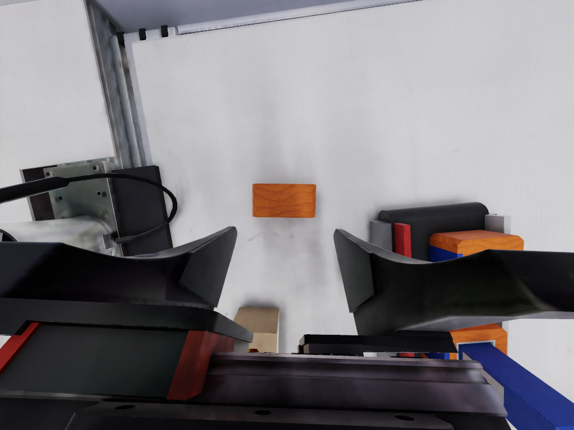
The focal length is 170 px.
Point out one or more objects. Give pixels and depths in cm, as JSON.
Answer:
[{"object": "orange block", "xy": [287, 199], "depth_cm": 15.7}]

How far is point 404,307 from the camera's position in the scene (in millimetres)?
63

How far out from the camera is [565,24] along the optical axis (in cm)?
19.6

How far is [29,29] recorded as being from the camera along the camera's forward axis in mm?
199

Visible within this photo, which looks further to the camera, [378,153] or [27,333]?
[378,153]

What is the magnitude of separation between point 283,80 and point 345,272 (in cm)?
23.1

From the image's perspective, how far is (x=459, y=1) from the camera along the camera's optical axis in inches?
7.70

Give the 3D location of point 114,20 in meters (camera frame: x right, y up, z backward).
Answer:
(-0.232, 0.263, -0.224)

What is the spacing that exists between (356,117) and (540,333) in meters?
0.391

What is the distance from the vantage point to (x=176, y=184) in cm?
22.0

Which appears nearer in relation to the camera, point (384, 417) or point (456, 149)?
point (384, 417)

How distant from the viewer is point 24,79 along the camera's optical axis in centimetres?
20.4

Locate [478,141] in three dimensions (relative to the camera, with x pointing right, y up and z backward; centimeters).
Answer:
(24.1, 9.2, -20.9)

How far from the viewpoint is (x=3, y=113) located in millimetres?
208

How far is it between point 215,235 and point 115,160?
0.726ft

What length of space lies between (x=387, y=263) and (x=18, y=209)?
1.397 feet

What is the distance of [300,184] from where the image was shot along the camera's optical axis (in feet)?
0.510

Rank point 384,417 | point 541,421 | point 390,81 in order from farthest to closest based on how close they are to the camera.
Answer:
point 390,81 > point 541,421 > point 384,417
